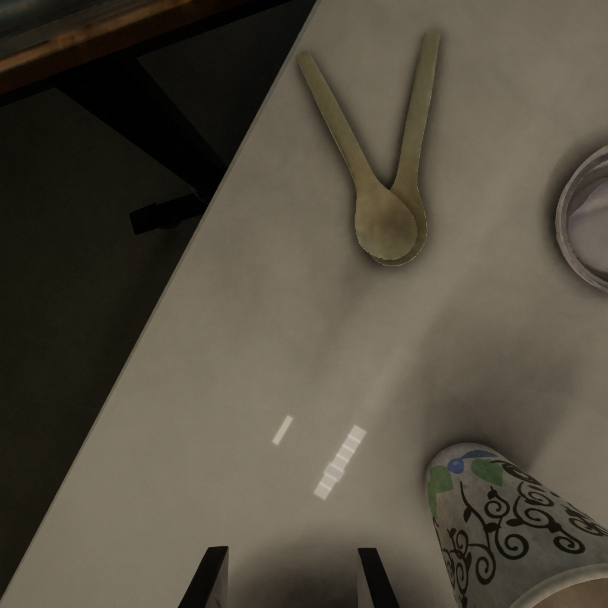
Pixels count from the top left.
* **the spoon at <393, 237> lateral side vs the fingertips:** Right
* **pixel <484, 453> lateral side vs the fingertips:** Right
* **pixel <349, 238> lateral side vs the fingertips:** Right
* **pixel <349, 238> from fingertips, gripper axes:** 3.4cm right / 15.3cm up / 7.7cm forward
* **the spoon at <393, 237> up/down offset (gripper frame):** 14.9cm up
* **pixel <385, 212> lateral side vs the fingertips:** Right
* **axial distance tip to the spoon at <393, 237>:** 6.6cm
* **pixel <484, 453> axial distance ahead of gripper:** 7.9cm
